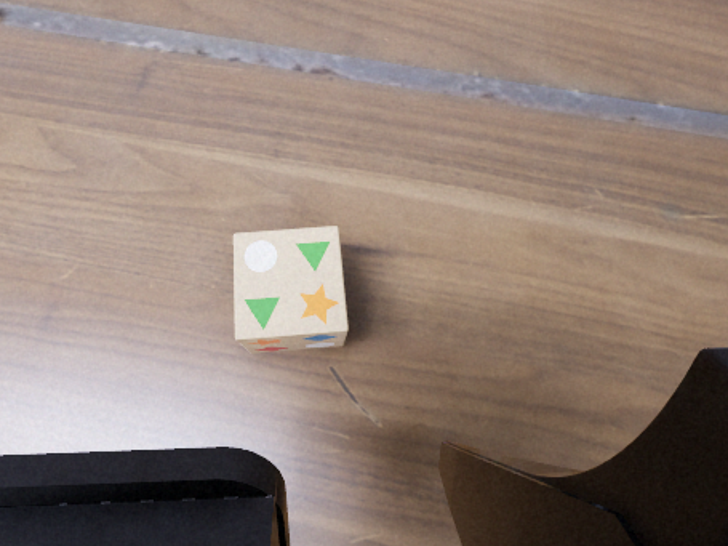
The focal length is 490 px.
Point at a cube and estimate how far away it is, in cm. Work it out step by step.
Pixel: (288, 287)
Edge pixels: (233, 293), (343, 285)
Apparent size = √((343 − 233)² + (293 − 285)²) = 110 px
True size ≈ 4.8 cm
Distance = focal length × true size / apparent size = 490 × 4.8 / 110 = 21.4 cm
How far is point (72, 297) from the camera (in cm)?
26.7
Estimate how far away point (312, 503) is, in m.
0.23
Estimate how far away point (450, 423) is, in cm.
24.5
